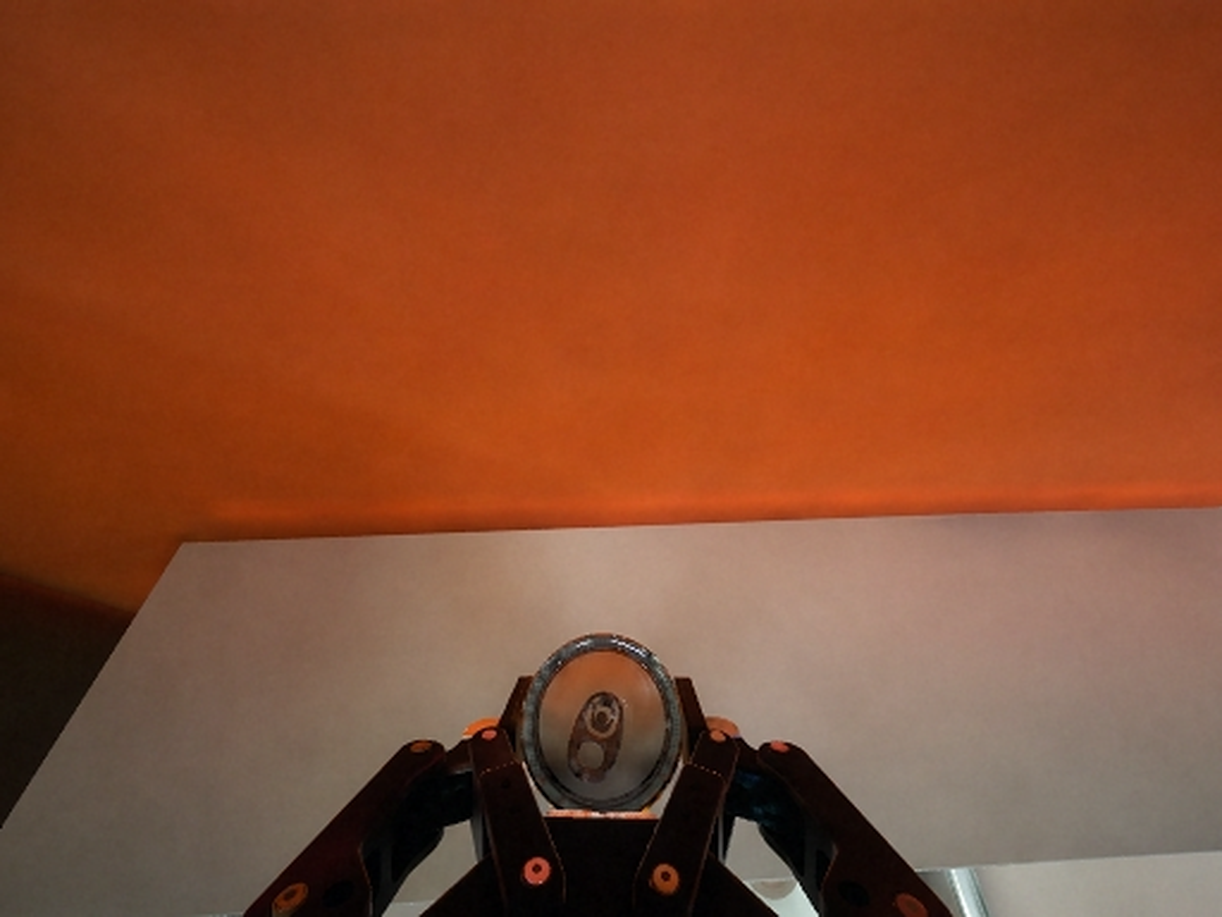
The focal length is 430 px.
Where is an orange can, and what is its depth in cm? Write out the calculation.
Pixel: (574, 705)
Edge pixels: (520, 723), (682, 723)
Size in pixels = 682 - 520 = 162 px
Actual size ≈ 5.4 cm
Depth = focal length × actual size / size in pixels = 430 × 5.4 / 162 = 14.3 cm
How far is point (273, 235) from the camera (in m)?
0.137
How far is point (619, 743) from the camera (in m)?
0.137
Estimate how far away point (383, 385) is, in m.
0.194
